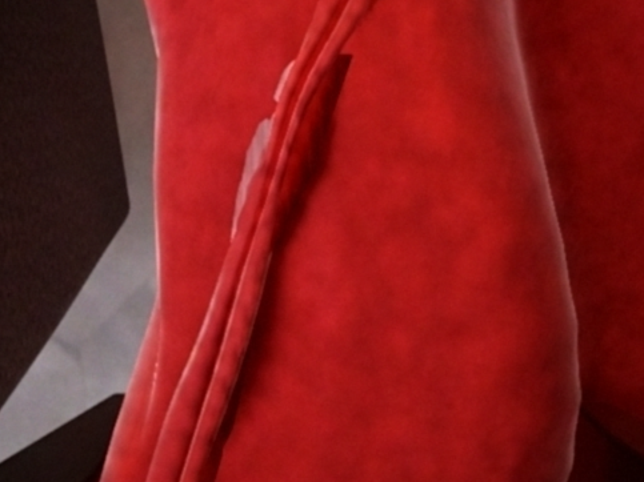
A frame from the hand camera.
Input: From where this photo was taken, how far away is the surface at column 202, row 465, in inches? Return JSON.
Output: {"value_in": 2.6}
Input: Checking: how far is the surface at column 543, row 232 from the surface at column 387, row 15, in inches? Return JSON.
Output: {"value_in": 0.7}
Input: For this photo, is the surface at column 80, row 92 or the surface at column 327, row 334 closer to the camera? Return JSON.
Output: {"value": "surface at column 327, row 334"}
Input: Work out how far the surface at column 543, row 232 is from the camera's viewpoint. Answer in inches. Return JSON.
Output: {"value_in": 2.6}
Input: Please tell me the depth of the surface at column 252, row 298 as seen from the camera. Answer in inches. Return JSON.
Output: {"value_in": 2.5}
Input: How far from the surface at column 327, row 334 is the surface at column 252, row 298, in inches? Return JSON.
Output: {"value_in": 0.2}
